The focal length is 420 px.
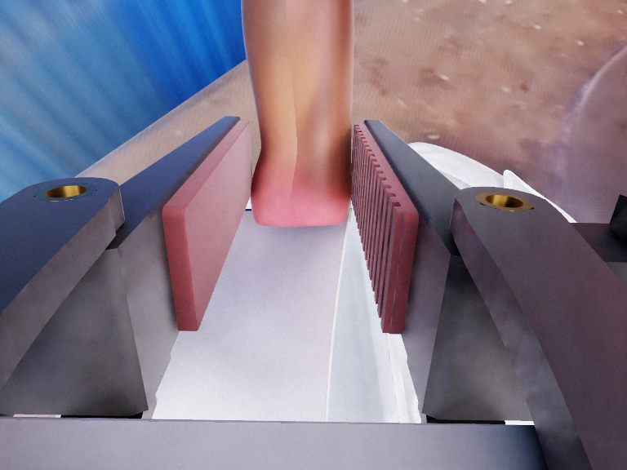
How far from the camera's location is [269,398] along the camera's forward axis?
13.5 centimetres

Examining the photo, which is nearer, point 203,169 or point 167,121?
point 203,169

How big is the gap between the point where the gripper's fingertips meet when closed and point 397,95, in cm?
39.4

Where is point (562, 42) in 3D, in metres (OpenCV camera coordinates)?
(0.289, -0.224, 0.487)

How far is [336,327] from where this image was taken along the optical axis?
37.0 cm

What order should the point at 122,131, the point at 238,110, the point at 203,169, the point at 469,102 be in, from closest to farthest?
the point at 203,169 → the point at 469,102 → the point at 238,110 → the point at 122,131

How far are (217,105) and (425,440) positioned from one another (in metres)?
0.521

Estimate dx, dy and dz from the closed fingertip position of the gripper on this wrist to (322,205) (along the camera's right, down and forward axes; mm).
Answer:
(6, 14, -5)

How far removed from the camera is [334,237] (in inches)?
4.96

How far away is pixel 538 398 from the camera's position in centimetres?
2.4

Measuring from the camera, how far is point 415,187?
0.066 meters

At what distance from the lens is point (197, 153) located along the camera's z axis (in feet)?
0.267

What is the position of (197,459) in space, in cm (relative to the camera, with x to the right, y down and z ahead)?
(-0.6, 1.2, 2.3)

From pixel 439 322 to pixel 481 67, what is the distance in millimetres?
512

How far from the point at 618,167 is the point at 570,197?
0.061 meters

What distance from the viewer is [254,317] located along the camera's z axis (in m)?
0.131

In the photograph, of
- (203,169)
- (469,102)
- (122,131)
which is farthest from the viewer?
(122,131)

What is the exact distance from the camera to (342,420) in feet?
1.111

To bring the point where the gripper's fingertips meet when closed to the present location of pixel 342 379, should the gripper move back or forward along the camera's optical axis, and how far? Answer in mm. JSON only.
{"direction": "forward", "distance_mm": 228}

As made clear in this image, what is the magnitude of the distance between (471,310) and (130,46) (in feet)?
3.999

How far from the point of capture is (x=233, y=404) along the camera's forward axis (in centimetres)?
13.6

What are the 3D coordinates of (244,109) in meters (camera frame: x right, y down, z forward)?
(-0.081, -0.148, 0.495)

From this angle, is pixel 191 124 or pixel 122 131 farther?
pixel 122 131

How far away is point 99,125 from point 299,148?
1.234 m

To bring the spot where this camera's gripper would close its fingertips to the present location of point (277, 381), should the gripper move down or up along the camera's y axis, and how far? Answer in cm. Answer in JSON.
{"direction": "down", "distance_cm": 6.9}

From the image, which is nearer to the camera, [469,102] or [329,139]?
[329,139]

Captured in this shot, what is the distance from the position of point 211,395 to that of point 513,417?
0.105 meters
